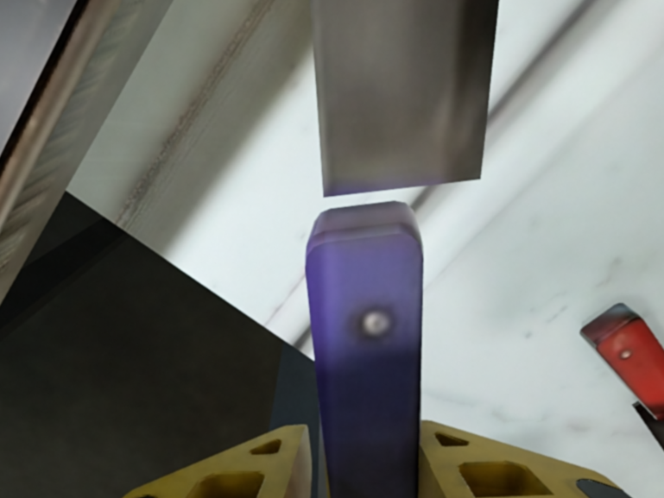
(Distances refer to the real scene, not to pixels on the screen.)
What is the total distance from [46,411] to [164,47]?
1437 millimetres

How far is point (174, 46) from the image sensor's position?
0.191 metres

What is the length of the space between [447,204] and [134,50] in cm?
14.5

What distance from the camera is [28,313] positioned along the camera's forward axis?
63.6 centimetres

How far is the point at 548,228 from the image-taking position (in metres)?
0.220

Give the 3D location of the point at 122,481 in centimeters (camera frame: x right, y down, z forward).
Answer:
(-69.9, 78.0, 135.0)

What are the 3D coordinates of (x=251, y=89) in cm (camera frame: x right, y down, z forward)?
(-3.4, -6.6, 19.6)

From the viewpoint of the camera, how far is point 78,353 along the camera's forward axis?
46.29 inches

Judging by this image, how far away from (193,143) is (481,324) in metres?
0.174

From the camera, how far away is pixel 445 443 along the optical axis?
0.260 feet

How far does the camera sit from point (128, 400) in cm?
123.4

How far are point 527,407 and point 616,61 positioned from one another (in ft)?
0.619

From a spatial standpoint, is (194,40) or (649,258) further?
(649,258)

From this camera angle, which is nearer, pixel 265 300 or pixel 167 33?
pixel 167 33

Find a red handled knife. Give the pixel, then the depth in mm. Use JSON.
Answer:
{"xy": [633, 339], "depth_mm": 217}

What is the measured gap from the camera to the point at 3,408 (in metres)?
1.241

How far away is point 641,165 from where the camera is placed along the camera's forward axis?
0.209m

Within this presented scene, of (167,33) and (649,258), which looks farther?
(649,258)
